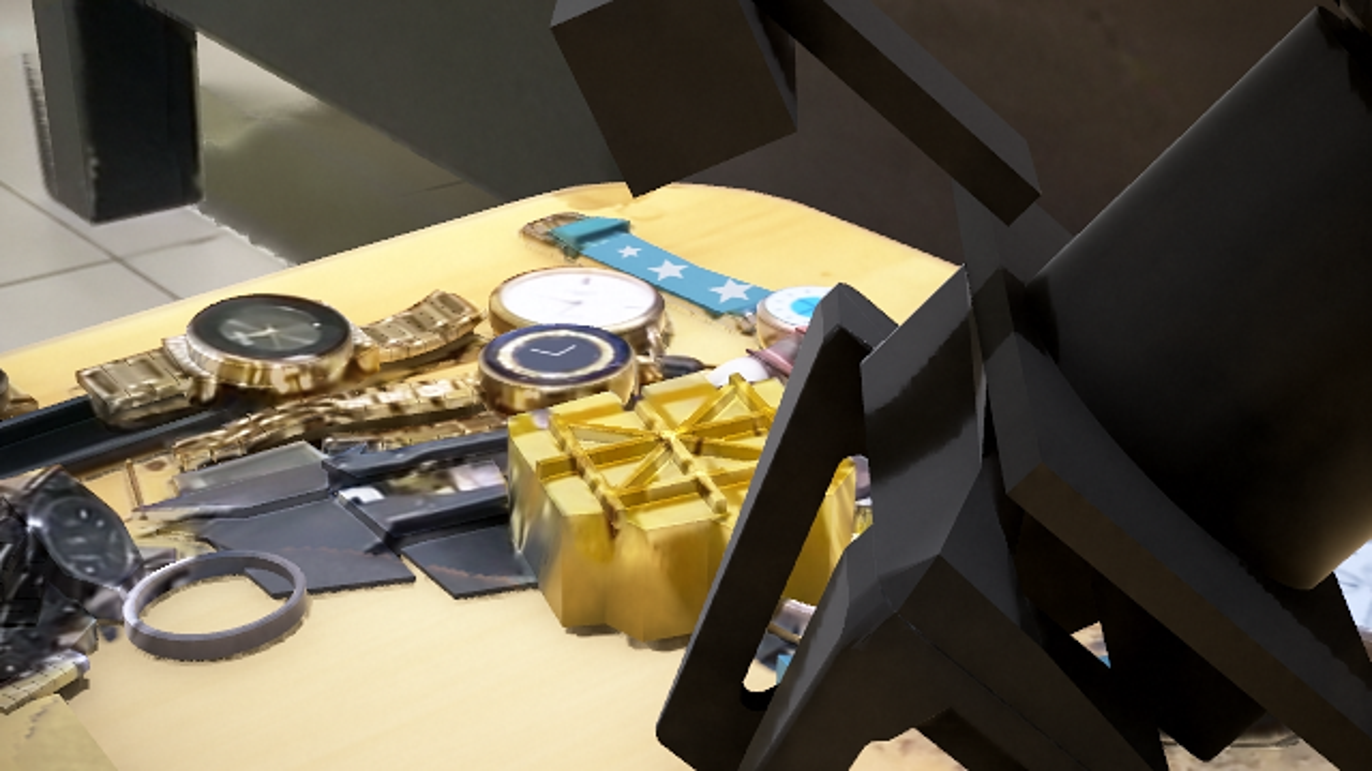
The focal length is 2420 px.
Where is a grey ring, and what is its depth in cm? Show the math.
Pixel: (264, 632)
Endpoints: (124, 603), (306, 603)
Span in the image = 306 - 124 = 182 px
Physical span ~ 3.4 cm
Distance = focal length * physical span / span in the image = 2420 * 3.4 / 182 = 45.2 cm
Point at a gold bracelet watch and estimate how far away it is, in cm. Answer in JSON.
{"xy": [256, 354], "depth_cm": 52.8}
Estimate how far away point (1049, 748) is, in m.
0.299
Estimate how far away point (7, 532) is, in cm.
45.8
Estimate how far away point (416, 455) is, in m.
0.507
